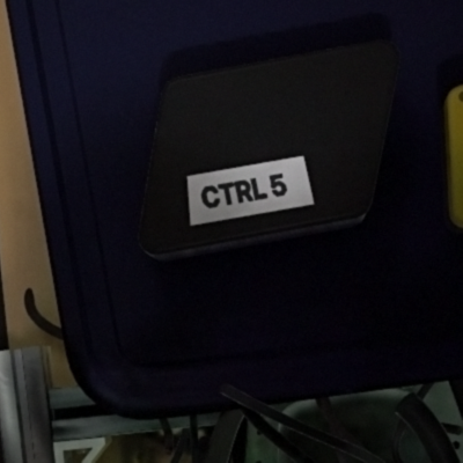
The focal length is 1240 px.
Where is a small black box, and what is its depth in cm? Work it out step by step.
Pixel: (300, 149)
Edge pixels: (148, 173), (386, 129)
Size in pixels = √((386 - 148)² + (173 - 129)²) = 242 px
Actual size ≈ 13.2 cm
Depth = focal length × actual size / size in pixels = 1240 × 13.2 / 242 = 67.6 cm
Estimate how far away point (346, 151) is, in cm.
67.4
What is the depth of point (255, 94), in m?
0.69
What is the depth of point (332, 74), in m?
0.68
